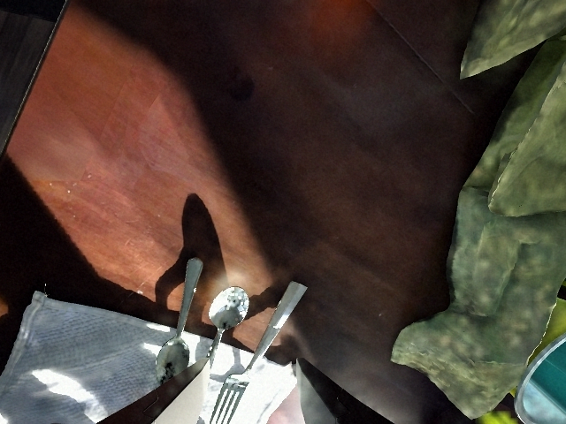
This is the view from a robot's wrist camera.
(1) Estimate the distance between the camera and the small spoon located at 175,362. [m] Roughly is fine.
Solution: 0.22 meters
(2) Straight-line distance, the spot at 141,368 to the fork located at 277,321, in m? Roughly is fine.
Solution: 0.15 meters
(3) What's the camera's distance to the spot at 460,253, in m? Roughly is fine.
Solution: 0.24 meters
